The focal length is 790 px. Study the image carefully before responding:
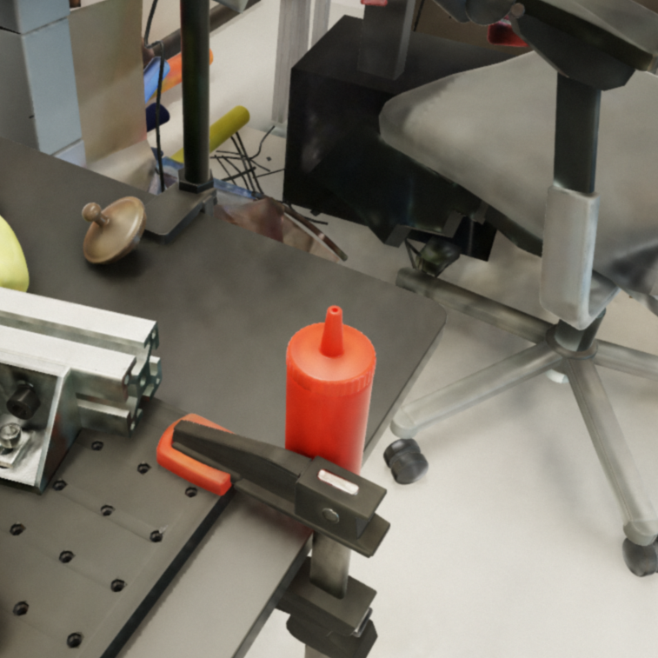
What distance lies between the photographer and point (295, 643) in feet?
3.434

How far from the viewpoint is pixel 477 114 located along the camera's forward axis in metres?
1.097

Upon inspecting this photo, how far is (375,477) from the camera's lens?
4.133ft

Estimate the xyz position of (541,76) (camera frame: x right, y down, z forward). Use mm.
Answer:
(332, -393, 1224)

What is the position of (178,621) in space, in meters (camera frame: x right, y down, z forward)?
(-0.060, 0.116, 0.312)

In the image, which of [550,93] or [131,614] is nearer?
[131,614]

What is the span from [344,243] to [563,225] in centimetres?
88.2

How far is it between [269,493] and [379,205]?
91.7 cm

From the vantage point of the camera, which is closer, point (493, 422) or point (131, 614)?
point (131, 614)

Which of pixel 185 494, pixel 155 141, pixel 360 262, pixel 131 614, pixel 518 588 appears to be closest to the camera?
pixel 131 614

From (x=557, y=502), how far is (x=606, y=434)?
139 millimetres

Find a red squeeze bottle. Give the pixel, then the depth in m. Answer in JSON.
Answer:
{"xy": [333, 361], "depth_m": 0.300}

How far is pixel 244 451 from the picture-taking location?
0.328 m

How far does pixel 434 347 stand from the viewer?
1.490 feet

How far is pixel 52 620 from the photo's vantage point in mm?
295

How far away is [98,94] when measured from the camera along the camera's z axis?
1.031m

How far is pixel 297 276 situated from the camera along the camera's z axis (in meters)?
0.478

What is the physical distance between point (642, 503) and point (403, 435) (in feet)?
1.183
